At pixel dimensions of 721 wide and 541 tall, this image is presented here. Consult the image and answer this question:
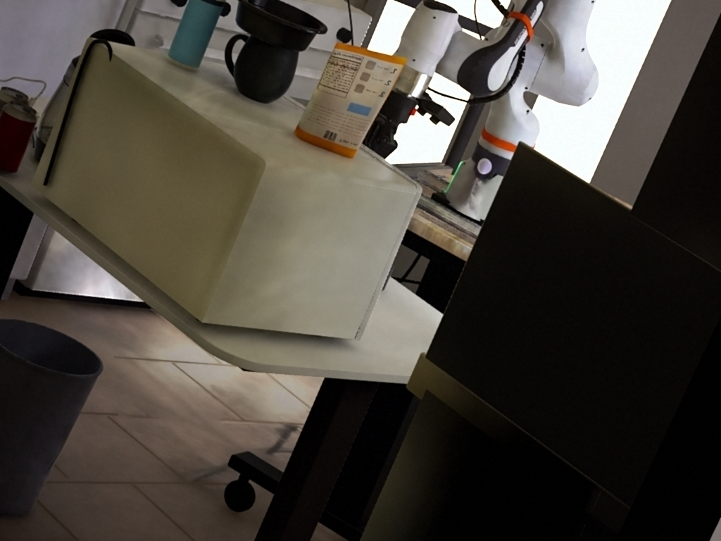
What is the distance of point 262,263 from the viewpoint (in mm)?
4109

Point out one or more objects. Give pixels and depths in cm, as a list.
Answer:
- blue label soap bottle (196, 46): 440.2 cm
- white microwave (237, 229): 404.4 cm
- black bowl (281, 26): 432.7 cm
- black mug (256, 65): 435.5 cm

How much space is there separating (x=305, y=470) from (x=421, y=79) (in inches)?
30.76

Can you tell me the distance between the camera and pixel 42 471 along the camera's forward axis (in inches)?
197.30

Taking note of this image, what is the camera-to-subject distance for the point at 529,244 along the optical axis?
3.616 m

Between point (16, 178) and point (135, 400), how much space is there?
1.495 metres

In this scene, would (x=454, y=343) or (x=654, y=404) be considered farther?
(x=454, y=343)

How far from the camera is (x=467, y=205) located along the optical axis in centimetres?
515.8

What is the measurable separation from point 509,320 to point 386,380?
702 mm

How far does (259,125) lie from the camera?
4.230 m

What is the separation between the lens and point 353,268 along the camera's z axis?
13.958ft

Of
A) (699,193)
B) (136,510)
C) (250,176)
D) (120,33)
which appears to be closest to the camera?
(699,193)

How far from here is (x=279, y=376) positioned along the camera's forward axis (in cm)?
651.0

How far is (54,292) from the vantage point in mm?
6361

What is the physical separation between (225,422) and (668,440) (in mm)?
2877

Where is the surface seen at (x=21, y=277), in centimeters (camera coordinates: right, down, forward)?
(-83.4, 1.6, 613.8)

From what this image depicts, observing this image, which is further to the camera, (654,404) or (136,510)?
(136,510)

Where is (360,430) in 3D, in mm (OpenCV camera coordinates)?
(1, 340, 5317)
